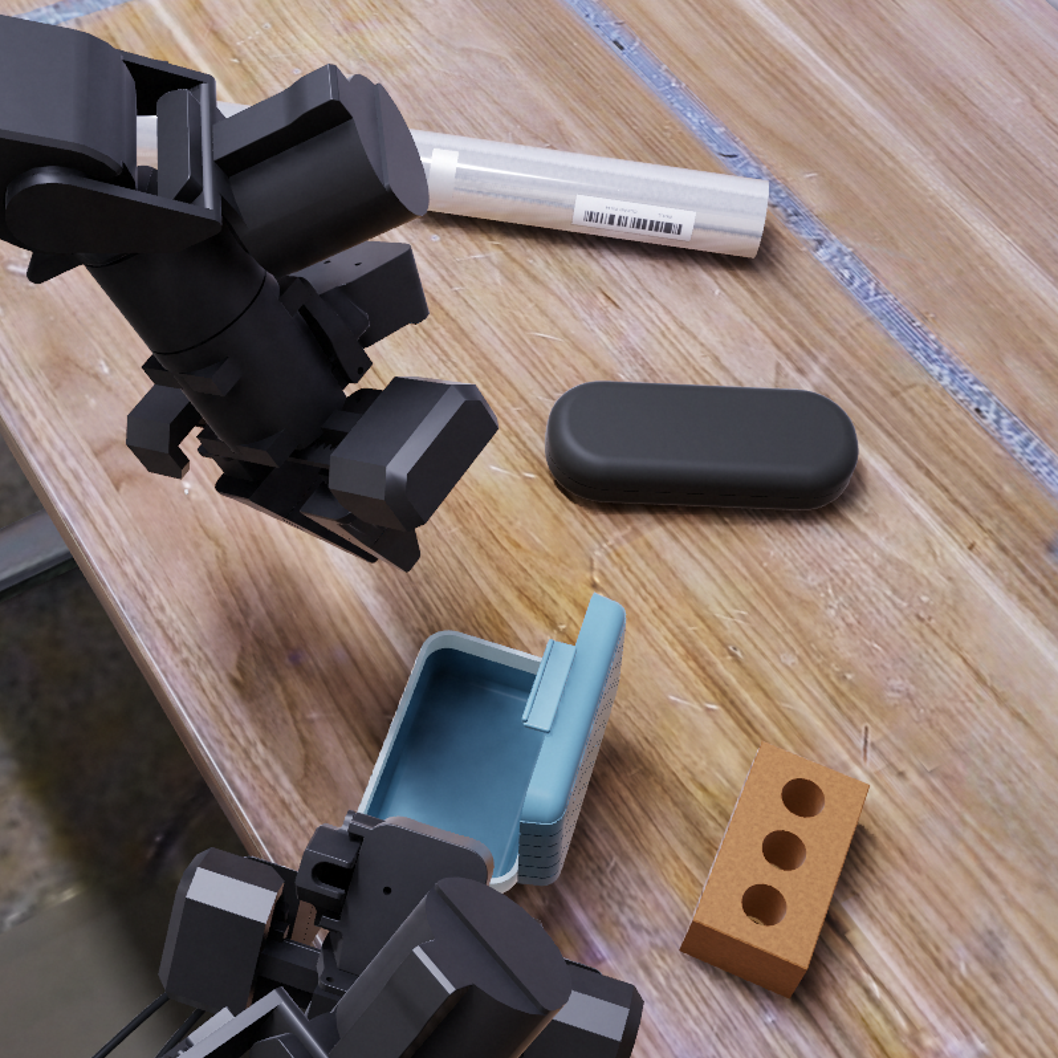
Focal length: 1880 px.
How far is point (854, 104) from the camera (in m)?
1.16
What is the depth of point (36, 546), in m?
1.95
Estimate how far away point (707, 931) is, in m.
0.81
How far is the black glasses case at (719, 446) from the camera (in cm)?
96.4
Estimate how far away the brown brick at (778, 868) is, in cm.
85.3
